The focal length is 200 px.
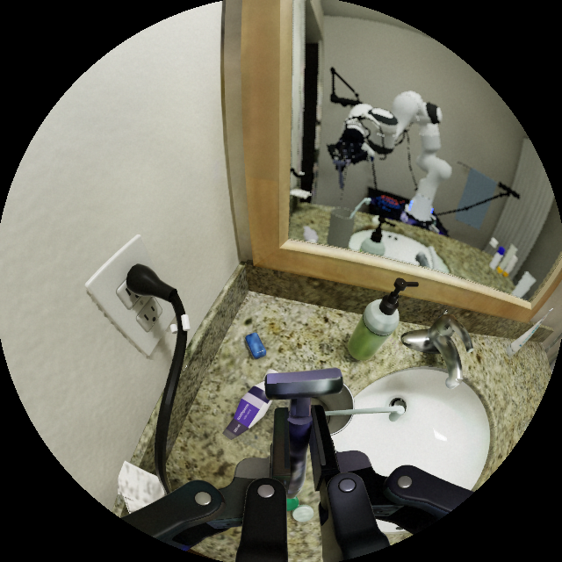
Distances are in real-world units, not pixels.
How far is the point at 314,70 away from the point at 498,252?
439 mm

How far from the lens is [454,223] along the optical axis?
22.6 cm

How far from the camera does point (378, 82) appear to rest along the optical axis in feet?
0.450

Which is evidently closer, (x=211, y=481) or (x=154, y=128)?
(x=154, y=128)

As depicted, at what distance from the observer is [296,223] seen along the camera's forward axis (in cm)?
32.4

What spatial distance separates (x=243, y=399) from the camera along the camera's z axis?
0.267 m

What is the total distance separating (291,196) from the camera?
0.293 meters

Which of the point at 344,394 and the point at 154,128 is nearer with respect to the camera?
the point at 154,128

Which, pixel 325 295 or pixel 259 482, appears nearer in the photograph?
pixel 259 482

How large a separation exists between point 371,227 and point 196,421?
0.428 metres

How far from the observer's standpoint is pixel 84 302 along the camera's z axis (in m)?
0.104

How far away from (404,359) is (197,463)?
41.9 centimetres

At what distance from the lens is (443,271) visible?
0.289 meters

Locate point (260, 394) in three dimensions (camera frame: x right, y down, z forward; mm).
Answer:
(-32, 174, 267)

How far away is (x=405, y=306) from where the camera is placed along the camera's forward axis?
357 millimetres

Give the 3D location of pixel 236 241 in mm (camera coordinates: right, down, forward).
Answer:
(-88, -77, 380)

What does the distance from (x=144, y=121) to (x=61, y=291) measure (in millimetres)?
164
